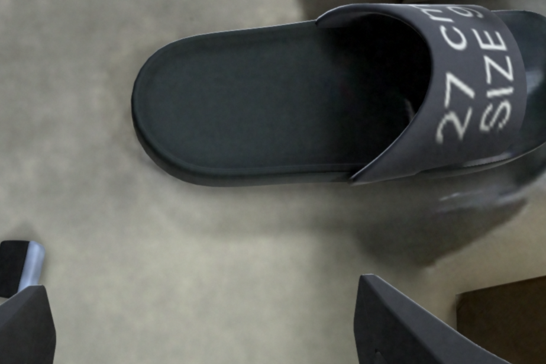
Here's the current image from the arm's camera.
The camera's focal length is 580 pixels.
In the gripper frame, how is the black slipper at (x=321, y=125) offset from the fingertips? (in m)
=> It's 0.061 m to the right, 0.057 m down and 0.207 m forward in the gripper's frame.
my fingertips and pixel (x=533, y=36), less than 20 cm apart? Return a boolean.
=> False
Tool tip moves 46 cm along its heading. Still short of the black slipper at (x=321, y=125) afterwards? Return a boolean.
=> False
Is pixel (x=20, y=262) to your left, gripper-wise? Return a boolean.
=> True
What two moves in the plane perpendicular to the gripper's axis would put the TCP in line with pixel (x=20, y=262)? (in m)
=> To line the gripper up with pixel (x=20, y=262) in its own frame, it should move 0.097 m to the left and 0.102 m down.
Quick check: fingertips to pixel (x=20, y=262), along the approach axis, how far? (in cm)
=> 14.9 cm along the approach axis.
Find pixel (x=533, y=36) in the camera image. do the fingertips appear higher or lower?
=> The fingertips are lower in the camera image.
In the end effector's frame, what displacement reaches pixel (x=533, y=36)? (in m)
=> Using the gripper's own axes, the move from the fingertips to pixel (x=533, y=36) is 0.200 m to the right, 0.025 m down and 0.263 m forward.
